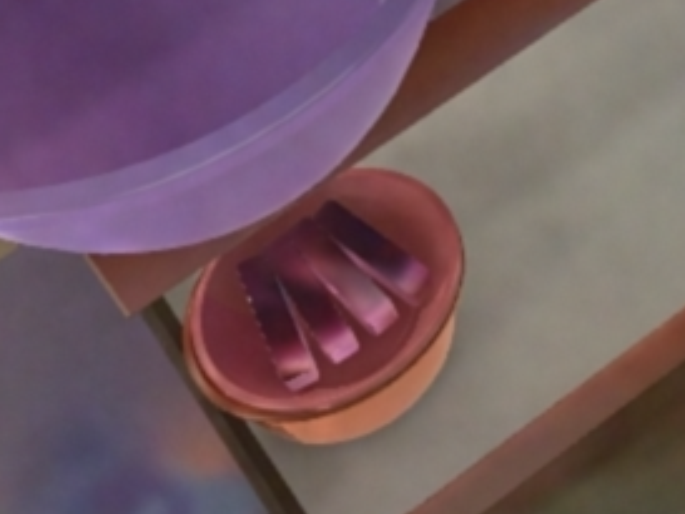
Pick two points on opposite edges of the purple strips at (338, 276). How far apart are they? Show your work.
Real span ~ 11.2 cm
Endpoints: (261, 333), (390, 240)
Span in the image = sqrt((390 - 261)**2 + (333 - 240)**2) = 159 px
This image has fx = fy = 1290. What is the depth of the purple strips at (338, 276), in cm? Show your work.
Distance = focal length * real span / span in the image = 1290 * 11.2 / 159 = 90.9 cm
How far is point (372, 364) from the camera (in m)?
0.97
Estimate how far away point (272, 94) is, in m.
0.56
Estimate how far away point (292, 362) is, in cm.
89.5
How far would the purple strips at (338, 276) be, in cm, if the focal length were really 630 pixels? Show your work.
Distance = focal length * real span / span in the image = 630 * 11.2 / 159 = 44.4 cm
